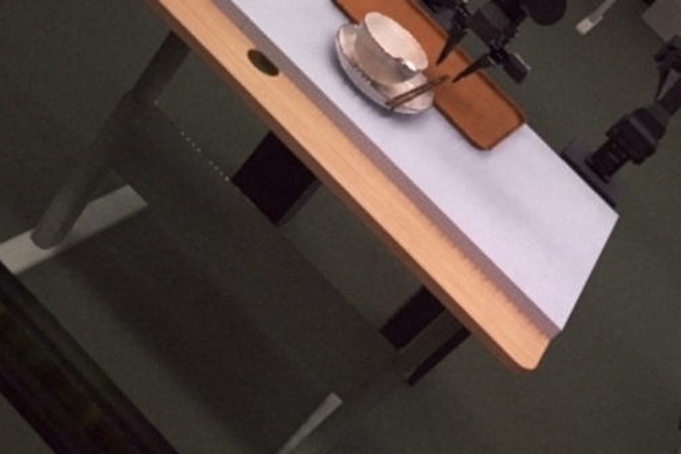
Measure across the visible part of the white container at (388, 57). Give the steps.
Actual span ≈ 10.5 cm
Endpoints: (358, 27), (409, 78)
Apparent span = sqrt((409 - 358)^2 + (78 - 27)^2) = 72 px
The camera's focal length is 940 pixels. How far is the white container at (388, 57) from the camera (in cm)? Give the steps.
Distance from the camera = focal length * actual span / apparent span = 940 * 10.5 / 72 = 137.1 cm
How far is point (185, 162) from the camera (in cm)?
147.0
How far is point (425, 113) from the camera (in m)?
1.47
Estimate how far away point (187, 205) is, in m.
1.50
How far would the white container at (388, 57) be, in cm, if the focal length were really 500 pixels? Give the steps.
Distance from the camera = focal length * actual span / apparent span = 500 * 10.5 / 72 = 72.9 cm
